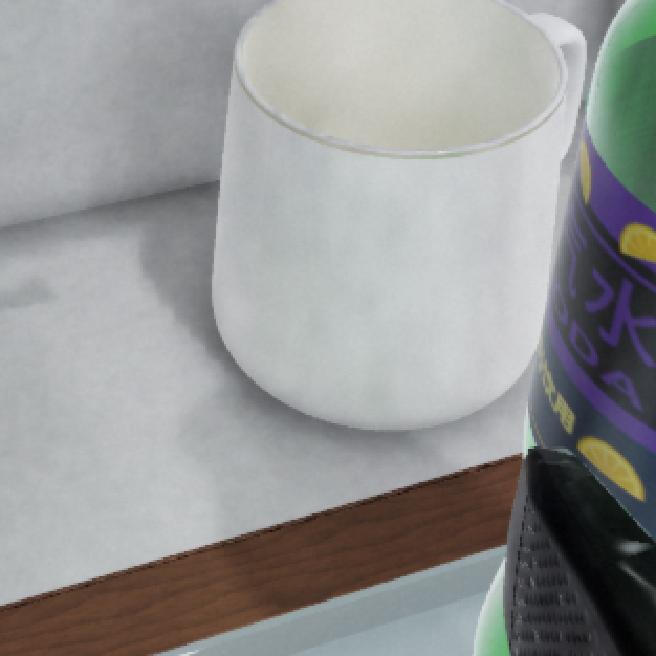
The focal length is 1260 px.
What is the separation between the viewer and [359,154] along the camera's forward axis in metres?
0.283

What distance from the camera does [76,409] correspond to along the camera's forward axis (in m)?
0.341

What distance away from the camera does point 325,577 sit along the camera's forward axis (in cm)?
31.0

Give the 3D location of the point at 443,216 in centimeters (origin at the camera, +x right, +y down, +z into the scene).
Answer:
(2.6, -2.6, 29.4)

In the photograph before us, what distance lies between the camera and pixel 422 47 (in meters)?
0.354

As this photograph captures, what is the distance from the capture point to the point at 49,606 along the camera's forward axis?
0.299 meters

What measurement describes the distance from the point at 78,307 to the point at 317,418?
0.080 m

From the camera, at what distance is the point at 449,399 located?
33.4 cm

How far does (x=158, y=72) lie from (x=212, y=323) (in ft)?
0.258

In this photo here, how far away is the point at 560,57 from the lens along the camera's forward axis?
312 millimetres

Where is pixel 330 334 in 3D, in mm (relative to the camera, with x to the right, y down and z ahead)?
(0, 1, 318)

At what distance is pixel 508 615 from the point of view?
0.144 meters
